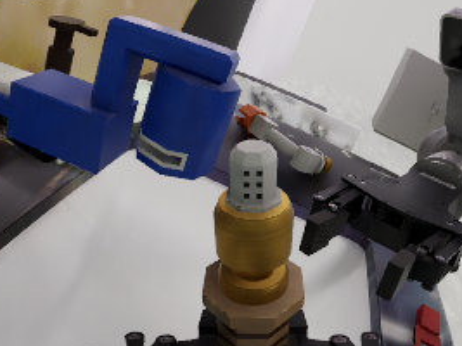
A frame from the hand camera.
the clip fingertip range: 22.5 centimetres
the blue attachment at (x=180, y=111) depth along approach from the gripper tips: 3.7 centimetres
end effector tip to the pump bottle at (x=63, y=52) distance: 29.0 centimetres
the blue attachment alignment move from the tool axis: left 3.4 centimetres; up 9.3 centimetres
